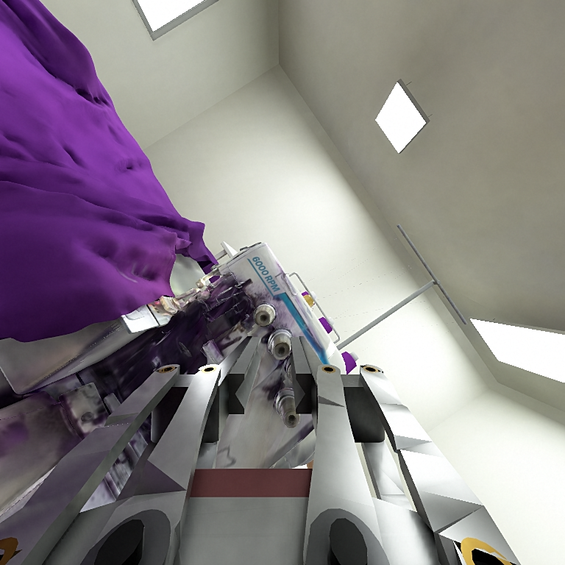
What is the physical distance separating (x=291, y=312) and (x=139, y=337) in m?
0.17

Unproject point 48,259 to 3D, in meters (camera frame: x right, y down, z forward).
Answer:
(-0.151, -0.015, 0.107)

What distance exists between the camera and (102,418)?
0.482 ft

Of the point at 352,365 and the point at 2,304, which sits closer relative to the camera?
the point at 2,304

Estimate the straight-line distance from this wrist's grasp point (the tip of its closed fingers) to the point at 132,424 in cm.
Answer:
10.4

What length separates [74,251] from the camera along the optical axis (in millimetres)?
116

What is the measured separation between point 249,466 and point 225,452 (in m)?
0.03

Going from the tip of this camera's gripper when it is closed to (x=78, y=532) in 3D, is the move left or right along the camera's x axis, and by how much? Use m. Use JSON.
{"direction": "left", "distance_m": 0.028}

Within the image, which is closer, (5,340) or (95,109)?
(5,340)

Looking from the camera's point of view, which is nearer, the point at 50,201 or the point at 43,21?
the point at 50,201

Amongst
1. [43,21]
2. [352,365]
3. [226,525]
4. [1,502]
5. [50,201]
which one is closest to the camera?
[226,525]

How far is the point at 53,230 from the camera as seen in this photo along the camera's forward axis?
113 millimetres

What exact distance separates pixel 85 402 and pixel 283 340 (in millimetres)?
177

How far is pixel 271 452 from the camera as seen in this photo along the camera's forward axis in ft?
0.60

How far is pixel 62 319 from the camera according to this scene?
0.347 feet

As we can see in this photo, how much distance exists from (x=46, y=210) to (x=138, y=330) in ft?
0.35

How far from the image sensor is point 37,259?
10.5 cm

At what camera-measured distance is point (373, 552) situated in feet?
0.07

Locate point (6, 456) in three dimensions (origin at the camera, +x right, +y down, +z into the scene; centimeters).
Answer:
(-15.7, 9.9, 9.5)

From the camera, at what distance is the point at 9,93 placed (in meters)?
0.17

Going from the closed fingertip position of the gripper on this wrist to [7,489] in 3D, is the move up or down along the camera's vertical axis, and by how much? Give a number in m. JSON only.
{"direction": "down", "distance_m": 0.055}

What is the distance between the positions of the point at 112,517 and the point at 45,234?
0.17 m

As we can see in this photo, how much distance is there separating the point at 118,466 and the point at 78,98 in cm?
43.0

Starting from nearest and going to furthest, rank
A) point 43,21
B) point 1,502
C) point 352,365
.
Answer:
1. point 1,502
2. point 43,21
3. point 352,365

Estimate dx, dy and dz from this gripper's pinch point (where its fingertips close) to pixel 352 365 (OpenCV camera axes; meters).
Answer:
(0.207, 0.186, 0.340)

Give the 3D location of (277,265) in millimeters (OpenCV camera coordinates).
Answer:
(-6, -21, 212)

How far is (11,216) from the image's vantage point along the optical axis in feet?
0.36
